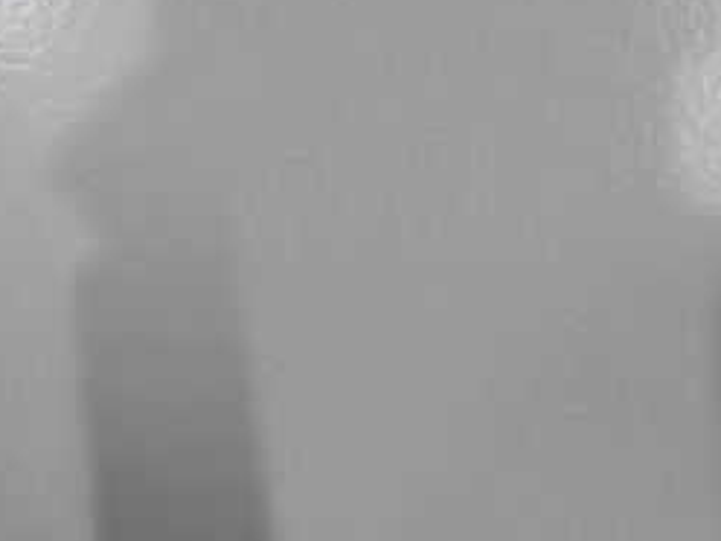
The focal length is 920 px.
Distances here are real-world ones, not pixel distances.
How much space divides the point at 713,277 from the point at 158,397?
0.08 meters

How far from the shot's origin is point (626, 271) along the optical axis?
13.0cm

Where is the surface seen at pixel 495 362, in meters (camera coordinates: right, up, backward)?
(0.018, -0.012, -0.131)

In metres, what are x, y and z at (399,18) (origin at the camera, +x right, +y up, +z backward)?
(0.005, 0.032, -0.115)

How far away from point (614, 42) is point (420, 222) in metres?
0.03

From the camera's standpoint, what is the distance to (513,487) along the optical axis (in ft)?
0.45

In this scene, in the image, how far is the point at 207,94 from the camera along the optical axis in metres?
0.11

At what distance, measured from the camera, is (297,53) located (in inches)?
4.50

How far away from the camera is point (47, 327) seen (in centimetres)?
12.1

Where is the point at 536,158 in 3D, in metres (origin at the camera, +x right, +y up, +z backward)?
(0.022, 0.015, -0.123)

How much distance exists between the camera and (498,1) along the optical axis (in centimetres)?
11.6

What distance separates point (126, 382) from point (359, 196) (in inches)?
1.60

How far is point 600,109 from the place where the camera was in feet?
0.40

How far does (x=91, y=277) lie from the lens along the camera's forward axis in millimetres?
120

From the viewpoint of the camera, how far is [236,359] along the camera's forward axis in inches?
4.96
